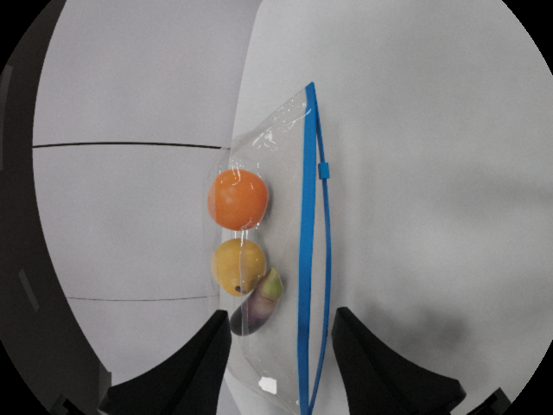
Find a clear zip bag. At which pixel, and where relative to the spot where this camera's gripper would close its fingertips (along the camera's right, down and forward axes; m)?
(292, 229), offset (0.007, -0.045, 0.039)

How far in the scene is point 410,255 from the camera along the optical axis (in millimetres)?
112

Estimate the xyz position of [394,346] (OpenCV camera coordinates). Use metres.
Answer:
(0.084, 0.099, 0.112)

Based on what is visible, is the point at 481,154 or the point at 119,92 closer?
the point at 481,154

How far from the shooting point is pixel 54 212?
0.919 feet

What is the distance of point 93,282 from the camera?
371 millimetres

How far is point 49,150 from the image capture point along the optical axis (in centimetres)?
24.0

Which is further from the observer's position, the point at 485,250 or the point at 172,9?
the point at 172,9

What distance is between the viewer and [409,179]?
11.3cm

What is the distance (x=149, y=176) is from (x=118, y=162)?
0.073 meters

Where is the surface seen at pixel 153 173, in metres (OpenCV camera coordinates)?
(-0.251, -0.069, 0.376)

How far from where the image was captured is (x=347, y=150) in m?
0.159

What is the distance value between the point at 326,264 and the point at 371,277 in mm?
36

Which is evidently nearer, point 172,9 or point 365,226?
point 365,226

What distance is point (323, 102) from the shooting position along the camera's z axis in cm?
18.1

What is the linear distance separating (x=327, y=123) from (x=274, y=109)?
0.115 metres

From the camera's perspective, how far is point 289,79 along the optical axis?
0.755ft
